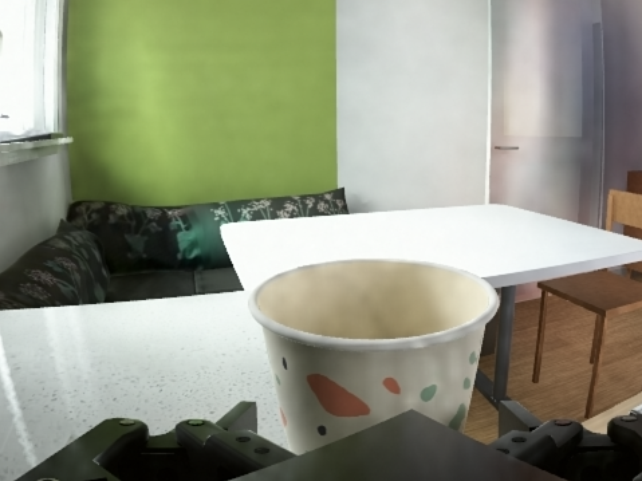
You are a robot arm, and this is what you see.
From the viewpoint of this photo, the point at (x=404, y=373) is 6 inches away.
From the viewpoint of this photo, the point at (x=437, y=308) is 8 inches away.
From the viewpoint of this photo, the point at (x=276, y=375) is 7 inches away.
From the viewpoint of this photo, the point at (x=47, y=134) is 52 inches away.
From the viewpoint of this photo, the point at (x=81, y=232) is 67 inches away.
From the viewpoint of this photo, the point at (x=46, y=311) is 18 inches away.
